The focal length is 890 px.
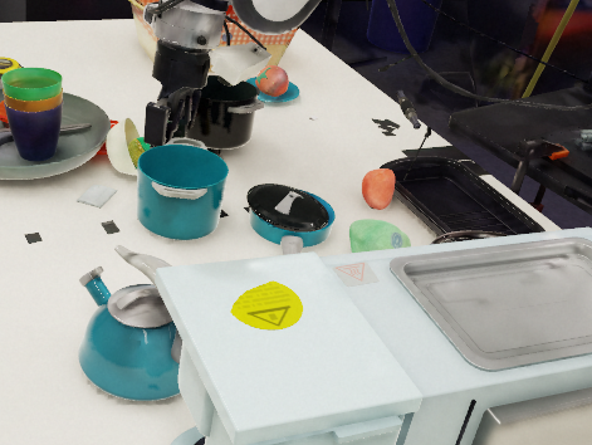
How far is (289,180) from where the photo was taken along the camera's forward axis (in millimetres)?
1293

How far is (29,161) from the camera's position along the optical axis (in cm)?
119.1

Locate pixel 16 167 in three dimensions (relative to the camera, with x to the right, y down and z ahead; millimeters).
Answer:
(-354, -70, 1115)

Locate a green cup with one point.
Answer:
(44,81)

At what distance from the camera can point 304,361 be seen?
0.63 meters

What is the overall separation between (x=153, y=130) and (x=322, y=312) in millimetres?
553

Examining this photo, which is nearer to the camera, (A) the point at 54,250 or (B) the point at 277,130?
(A) the point at 54,250

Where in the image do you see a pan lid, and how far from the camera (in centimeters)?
(262, 201), 114.7 centimeters

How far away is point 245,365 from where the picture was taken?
612mm

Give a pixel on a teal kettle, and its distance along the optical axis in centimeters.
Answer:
[137, 373], 83.9 centimeters

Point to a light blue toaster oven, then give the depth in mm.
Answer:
(386, 395), 610 mm

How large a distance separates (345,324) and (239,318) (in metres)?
0.08

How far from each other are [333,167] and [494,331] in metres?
0.66

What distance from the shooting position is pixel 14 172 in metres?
1.12

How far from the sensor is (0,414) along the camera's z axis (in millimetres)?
813

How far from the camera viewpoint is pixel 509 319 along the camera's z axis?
0.74 metres

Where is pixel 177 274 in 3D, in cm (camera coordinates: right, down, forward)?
(-9.2, 4.1, 69.0)

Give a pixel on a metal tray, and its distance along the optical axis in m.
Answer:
(577, 293), 0.790 m

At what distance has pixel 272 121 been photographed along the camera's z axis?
4.772 feet

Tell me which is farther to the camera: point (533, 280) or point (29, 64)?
point (29, 64)

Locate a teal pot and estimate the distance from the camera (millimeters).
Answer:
(166, 199), 1071 millimeters

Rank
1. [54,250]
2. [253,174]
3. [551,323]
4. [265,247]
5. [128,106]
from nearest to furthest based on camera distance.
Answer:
[551,323] → [54,250] → [265,247] → [253,174] → [128,106]

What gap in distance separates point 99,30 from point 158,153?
62.1cm
